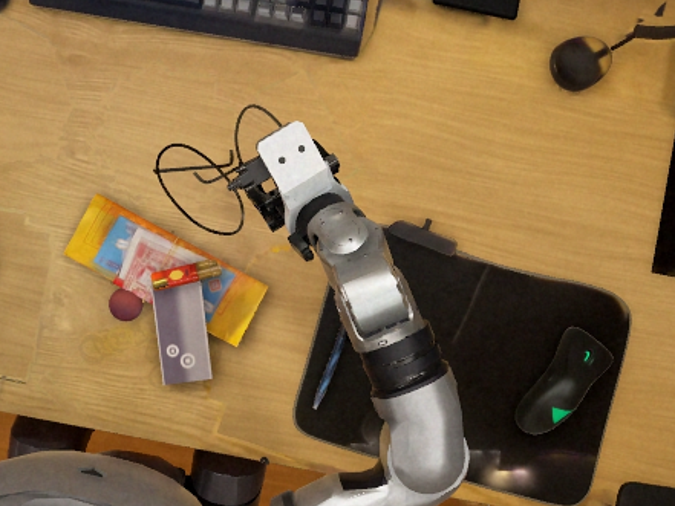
Please report the distance between the lens and the flat rectangular box. Use millimetres. -> Around 1035 mm.
Please check if the flat rectangular box's width goes beyond 77 mm. Reply YES or NO. -> NO.
Which is larger in absolute terms, the black curved case at (565, 375) or the flat rectangular box? -> The black curved case.
Is the eyeglasses at (198, 199) or the black curved case at (565, 375) the nearer one? -> The eyeglasses.
How wide does the black curved case at (565, 375) measure (millimetres)? -> Around 50 mm.
